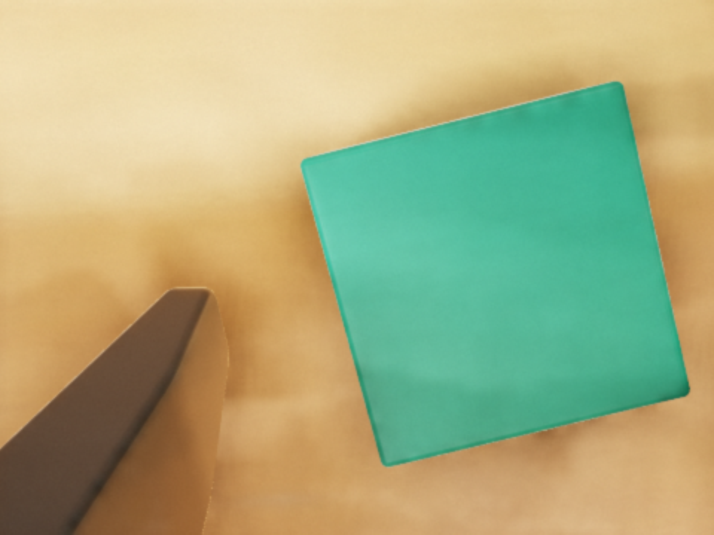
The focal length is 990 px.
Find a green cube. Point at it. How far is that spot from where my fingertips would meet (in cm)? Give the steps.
Where the fingertips would meet: pixel (481, 325), depth ≈ 10.0 cm
Green cube: pixel (500, 323), depth ≈ 8.9 cm
Forward = object depth - fingertip depth = 8.9 - 10.0 = -1.1 cm
Right of the fingertips ≈ 0.2 cm
Down from the fingertips ≈ -0.1 cm
Distance = √(forward² + right² + down²) = √((-1.1)² + 0.2² + (-0.1)²) = 1.1 cm
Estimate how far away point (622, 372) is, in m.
0.09
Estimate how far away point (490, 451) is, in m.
0.12
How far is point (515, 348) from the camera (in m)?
0.09
